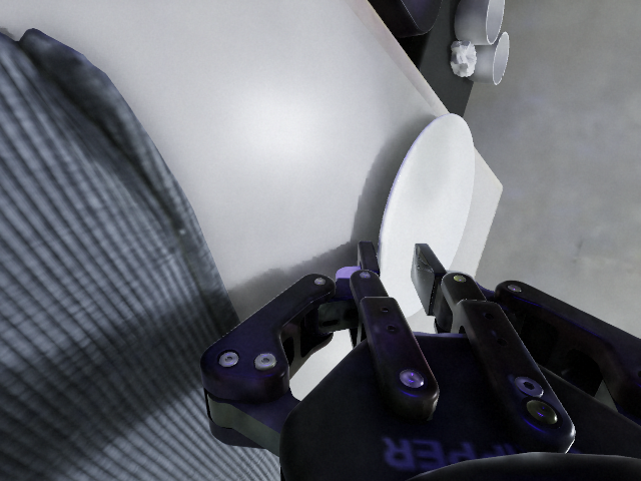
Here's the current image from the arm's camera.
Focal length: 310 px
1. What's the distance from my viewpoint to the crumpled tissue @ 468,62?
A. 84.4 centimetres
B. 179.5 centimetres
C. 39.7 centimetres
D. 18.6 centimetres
A
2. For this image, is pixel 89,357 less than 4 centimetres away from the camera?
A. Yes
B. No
B
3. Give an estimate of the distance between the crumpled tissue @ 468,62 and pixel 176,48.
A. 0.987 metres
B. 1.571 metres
A
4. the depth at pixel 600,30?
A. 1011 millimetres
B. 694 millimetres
A
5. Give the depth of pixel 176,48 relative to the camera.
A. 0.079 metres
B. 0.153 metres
A
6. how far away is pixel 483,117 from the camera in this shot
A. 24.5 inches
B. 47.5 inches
B
